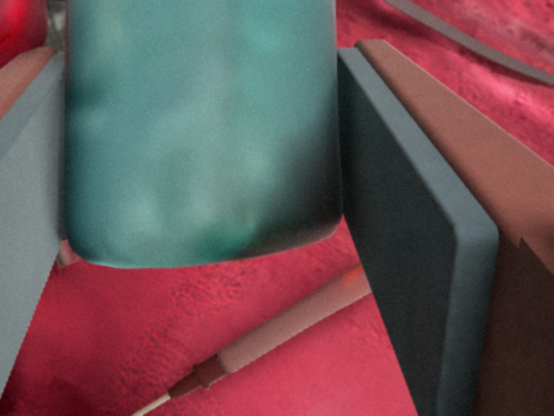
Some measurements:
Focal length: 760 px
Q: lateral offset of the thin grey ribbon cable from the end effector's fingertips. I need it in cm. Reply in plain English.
Looks like 8.1 centimetres right.
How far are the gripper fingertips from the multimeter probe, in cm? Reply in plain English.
The gap is 15.7 centimetres.
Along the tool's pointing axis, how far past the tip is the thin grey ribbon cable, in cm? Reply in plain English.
Around 14.1 centimetres forward.
